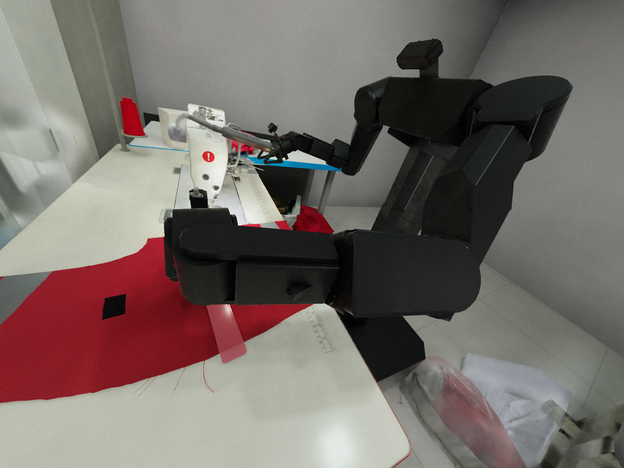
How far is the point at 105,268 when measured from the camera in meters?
0.363

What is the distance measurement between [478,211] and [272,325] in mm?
353

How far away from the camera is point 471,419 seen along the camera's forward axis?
0.801 m

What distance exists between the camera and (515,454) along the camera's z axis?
76.0 cm

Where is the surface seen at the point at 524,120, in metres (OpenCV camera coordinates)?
(0.328, -0.175, 0.316)

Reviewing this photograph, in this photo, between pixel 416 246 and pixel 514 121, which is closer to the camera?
pixel 416 246

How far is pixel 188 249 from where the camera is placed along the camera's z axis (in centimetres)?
17.2

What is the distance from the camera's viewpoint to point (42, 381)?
229 millimetres

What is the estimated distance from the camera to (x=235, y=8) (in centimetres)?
140.9

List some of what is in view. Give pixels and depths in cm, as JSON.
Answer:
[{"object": "translucent pink strip", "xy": [230, 347], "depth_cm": 30.1}, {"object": "red cone", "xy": [131, 126], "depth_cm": 71.7}, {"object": "grey machine lamp", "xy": [177, 128], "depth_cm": 42.1}]

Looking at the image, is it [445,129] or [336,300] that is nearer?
[336,300]

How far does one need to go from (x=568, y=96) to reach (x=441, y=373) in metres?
1.047

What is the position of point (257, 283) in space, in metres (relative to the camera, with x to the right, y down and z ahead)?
(-0.053, 0.049, 0.200)

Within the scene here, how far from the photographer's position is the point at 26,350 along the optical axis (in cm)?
24.7

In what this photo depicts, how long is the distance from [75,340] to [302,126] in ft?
7.066

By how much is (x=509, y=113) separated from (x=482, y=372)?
55.93 inches

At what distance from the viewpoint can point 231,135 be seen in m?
0.347

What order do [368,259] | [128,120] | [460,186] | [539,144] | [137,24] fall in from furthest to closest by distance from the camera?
[137,24] > [128,120] > [539,144] > [460,186] > [368,259]
